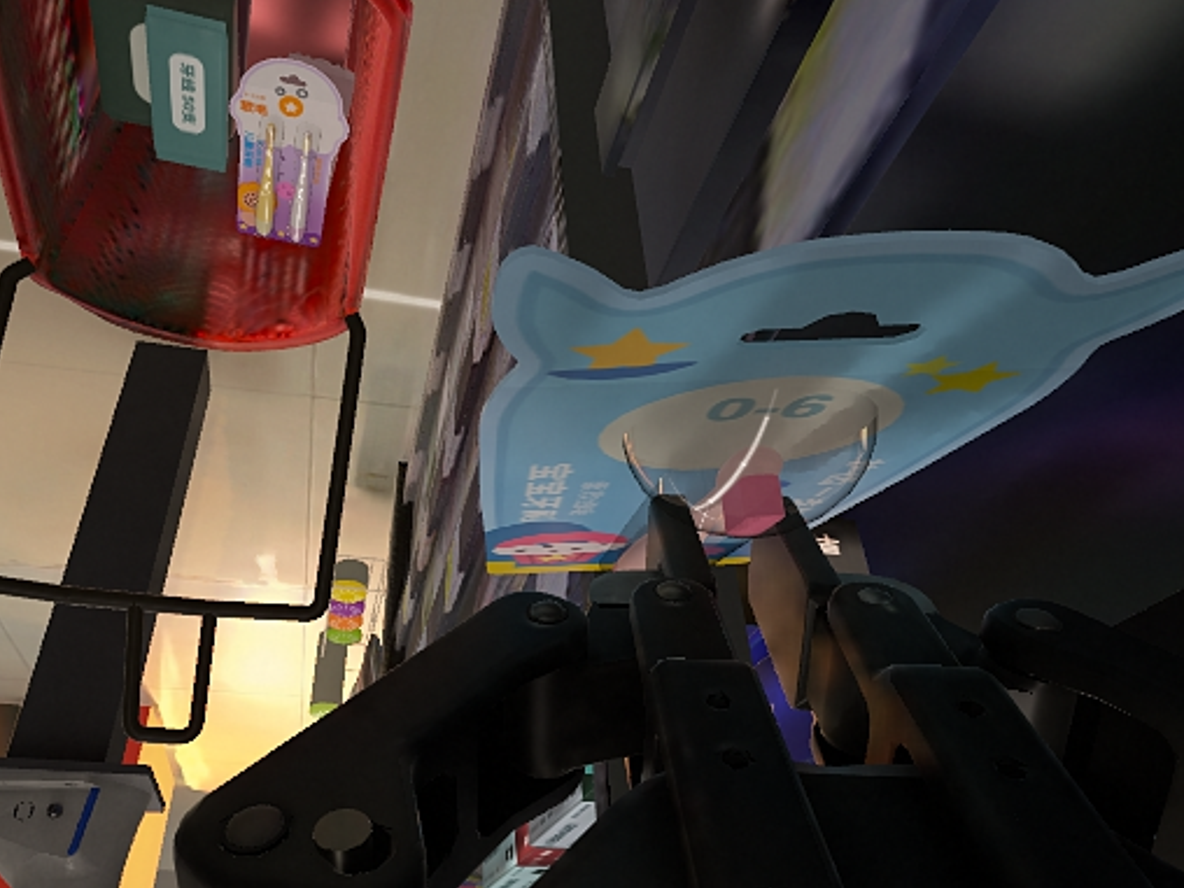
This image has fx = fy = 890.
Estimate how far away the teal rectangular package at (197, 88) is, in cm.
85.6
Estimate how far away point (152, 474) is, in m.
1.34
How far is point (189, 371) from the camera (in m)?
1.46
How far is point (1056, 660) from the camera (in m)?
0.11
